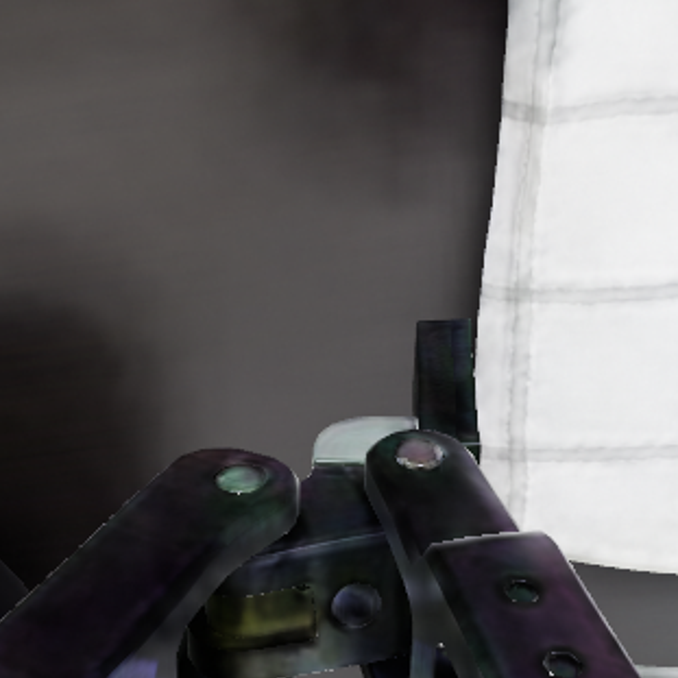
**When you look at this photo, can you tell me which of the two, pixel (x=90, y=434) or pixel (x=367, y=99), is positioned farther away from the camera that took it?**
pixel (x=90, y=434)

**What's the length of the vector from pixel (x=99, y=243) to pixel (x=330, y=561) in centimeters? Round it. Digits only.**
12

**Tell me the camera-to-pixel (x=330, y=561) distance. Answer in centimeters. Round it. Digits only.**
12

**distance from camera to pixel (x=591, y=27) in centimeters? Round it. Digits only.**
19

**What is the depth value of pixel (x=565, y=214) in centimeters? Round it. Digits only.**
21

